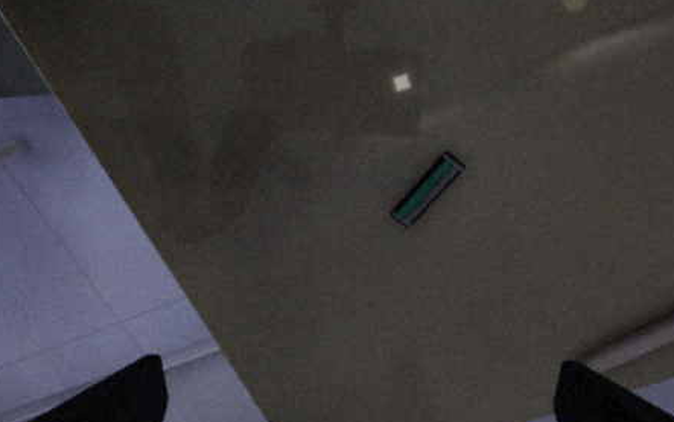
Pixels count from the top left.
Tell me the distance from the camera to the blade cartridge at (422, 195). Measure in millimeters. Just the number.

222

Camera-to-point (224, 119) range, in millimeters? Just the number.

210

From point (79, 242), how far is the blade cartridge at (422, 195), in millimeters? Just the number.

1055

